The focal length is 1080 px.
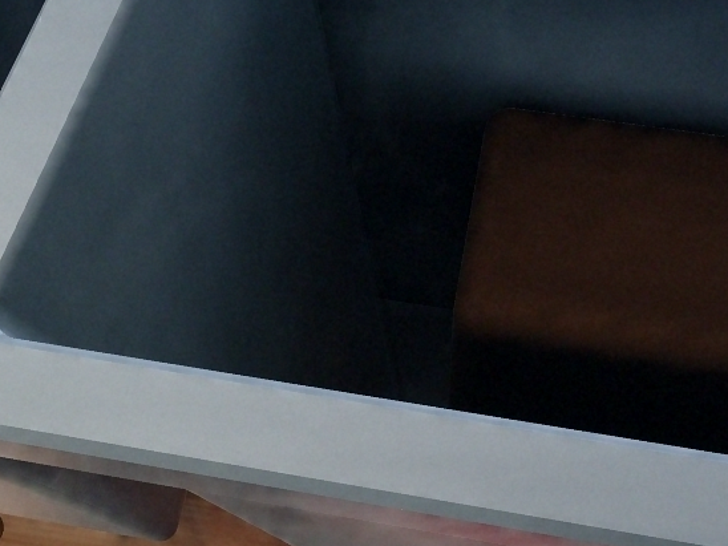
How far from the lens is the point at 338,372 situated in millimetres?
111

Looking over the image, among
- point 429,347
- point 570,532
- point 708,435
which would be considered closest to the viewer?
point 570,532

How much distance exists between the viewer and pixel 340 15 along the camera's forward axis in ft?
0.264

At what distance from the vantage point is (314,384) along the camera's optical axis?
104 millimetres

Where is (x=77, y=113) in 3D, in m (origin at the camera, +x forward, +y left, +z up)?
(0.054, 0.014, 0.008)

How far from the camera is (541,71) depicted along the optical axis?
3.22 inches

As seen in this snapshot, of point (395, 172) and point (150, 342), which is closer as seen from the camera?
point (150, 342)

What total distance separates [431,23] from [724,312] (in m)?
0.030

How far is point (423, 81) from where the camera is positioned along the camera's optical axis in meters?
0.086

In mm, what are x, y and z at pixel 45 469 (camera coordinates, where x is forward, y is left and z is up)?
(108, 32, -20)

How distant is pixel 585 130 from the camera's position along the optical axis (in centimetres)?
8.4

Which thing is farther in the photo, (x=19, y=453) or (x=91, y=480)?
(x=91, y=480)

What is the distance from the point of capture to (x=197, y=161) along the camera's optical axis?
6.7cm

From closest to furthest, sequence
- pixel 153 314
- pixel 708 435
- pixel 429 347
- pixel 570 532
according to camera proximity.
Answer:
pixel 570 532 < pixel 153 314 < pixel 708 435 < pixel 429 347

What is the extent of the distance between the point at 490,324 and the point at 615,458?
32mm

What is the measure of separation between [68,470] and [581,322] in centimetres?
6.3

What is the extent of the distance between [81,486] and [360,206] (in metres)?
0.045

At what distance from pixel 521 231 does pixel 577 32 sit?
15mm

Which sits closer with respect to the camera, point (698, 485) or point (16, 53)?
point (698, 485)

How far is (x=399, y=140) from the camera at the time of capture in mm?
94

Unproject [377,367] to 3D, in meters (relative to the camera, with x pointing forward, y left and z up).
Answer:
(0.135, -0.002, -0.012)

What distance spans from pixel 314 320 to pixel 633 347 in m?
0.032

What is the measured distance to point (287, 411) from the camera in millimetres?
48
